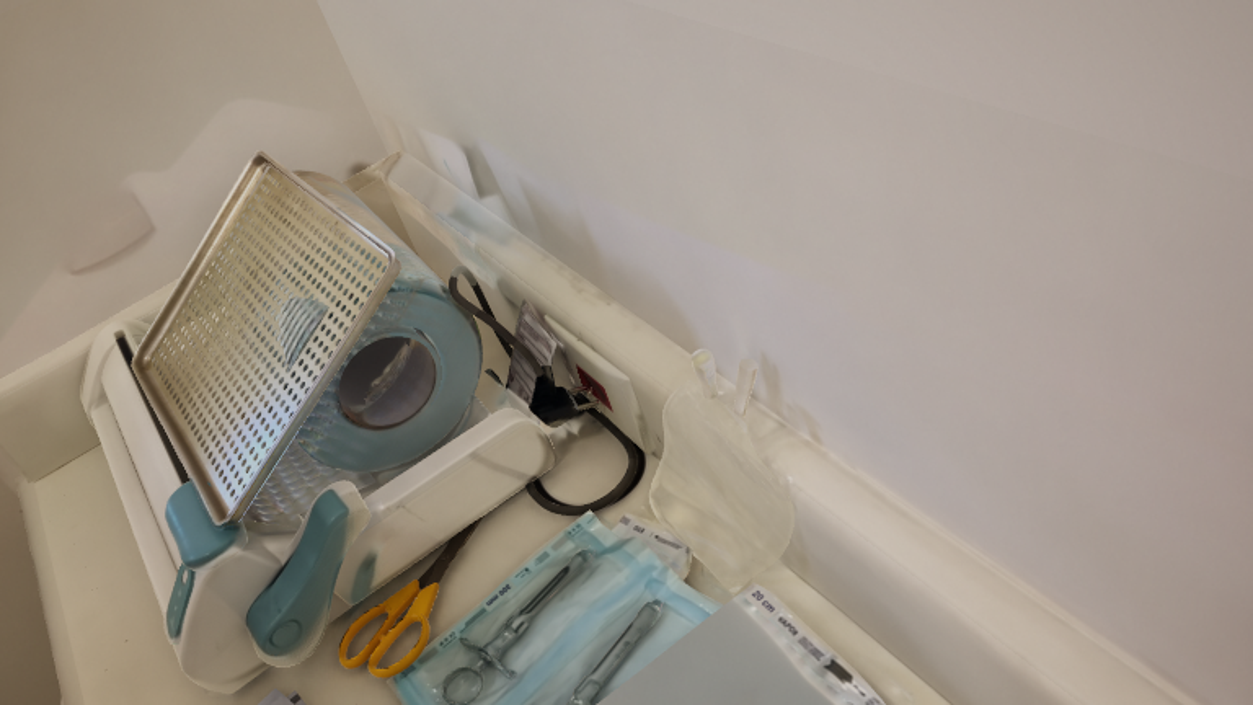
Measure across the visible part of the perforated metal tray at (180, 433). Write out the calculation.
Real size ≈ 22.4 cm
Edge pixels: (176, 451), (332, 203)
Size in pixels = √((332 - 176)² + (451 - 203)²) = 293 px
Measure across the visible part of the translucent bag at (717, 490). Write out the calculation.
Real size ≈ 14.4 cm
Edge pixels: (690, 380), (741, 587)
Size in pixels = √((741 - 690)² + (587 - 380)²) = 213 px
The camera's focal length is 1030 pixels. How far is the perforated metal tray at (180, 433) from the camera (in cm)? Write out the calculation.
Distance from the camera = focal length × real size / size in pixels = 1030 × 22.4 / 293 = 78.7 cm
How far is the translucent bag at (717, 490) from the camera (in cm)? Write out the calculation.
Distance from the camera = focal length × real size / size in pixels = 1030 × 14.4 / 213 = 69.6 cm
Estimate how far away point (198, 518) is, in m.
0.711
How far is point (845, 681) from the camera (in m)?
0.601
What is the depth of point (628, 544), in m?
0.728
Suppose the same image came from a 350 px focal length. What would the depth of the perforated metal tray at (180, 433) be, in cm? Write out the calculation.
Distance from the camera = focal length × real size / size in pixels = 350 × 22.4 / 293 = 26.8 cm
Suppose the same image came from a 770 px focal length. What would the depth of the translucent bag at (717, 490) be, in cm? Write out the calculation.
Distance from the camera = focal length × real size / size in pixels = 770 × 14.4 / 213 = 52.1 cm
